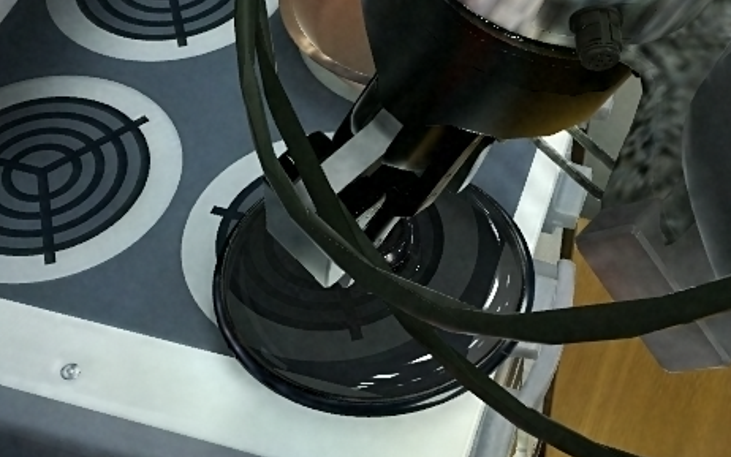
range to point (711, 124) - 0.185 m
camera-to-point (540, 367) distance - 0.627 m
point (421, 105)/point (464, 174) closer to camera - point (421, 105)
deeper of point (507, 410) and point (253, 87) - point (253, 87)
